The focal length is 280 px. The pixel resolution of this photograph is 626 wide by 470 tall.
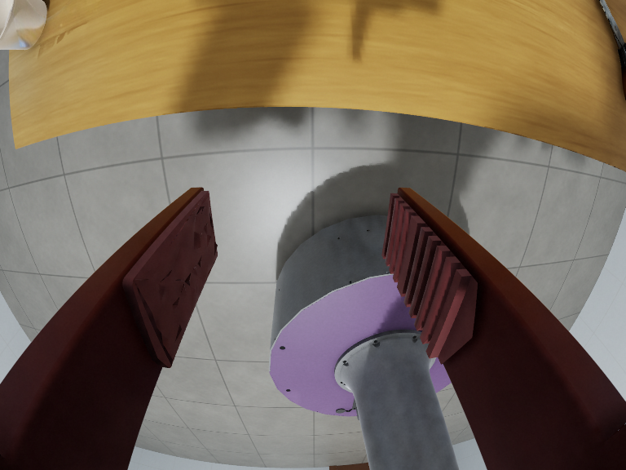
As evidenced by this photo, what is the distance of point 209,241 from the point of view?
7.2 centimetres

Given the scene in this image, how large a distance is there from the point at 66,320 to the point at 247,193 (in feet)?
2.33

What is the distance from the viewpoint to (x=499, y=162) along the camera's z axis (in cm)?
69.2

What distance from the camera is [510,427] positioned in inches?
0.99

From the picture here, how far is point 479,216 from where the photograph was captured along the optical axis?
772mm

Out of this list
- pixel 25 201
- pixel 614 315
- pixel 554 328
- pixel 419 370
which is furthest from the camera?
pixel 614 315

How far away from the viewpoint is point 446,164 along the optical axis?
69.4 cm

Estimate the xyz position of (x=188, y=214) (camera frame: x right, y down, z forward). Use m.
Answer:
(-0.028, -0.005, 0.059)

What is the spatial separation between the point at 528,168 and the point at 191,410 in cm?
189.0

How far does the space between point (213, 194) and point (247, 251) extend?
0.630 ft

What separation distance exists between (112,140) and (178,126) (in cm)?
22.2

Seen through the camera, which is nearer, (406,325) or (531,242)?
(406,325)

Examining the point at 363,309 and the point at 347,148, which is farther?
the point at 347,148

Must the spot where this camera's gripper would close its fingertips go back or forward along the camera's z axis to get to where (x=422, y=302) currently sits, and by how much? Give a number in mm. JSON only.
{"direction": "back", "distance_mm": 26}

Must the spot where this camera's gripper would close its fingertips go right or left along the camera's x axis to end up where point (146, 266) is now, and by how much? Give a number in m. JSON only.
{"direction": "left", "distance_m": 0.023}

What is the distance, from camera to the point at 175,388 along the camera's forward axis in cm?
113.7

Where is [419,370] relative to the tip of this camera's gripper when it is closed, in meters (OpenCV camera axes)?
(0.222, 0.282, 0.422)

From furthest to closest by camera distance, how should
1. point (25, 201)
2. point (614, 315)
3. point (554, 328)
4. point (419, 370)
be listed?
point (614, 315) > point (25, 201) > point (419, 370) > point (554, 328)

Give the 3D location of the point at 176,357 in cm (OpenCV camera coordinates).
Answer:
(-57.9, 52.0, 101.6)

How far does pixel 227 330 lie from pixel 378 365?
2.005 ft

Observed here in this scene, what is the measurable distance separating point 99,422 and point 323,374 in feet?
2.18

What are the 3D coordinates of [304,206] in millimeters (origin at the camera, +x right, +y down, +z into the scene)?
(-23, -74, 737)

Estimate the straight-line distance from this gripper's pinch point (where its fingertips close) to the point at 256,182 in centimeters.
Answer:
65.0

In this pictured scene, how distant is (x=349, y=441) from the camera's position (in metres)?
1.48

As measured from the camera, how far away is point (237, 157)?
667 mm

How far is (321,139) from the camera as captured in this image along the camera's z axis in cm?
65.7
